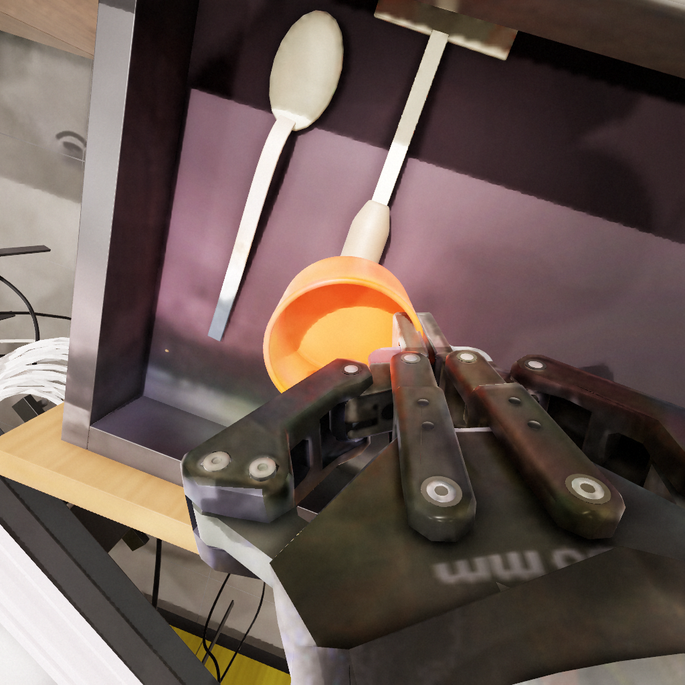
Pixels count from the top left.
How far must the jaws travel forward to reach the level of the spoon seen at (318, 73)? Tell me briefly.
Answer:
Roughly 0.112 m.
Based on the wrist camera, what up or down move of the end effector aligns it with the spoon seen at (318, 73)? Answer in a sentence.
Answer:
It's 0.102 m up.
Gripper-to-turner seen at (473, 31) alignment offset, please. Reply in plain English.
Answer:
0.041 m to the right and 0.120 m up to line up with the turner seen at (473, 31).
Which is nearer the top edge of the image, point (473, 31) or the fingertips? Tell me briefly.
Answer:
Point (473, 31) is nearer the top of the image than the fingertips.
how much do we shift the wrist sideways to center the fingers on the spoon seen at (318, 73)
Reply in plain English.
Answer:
Roughly 0.038 m to the left for the spoon seen at (318, 73).
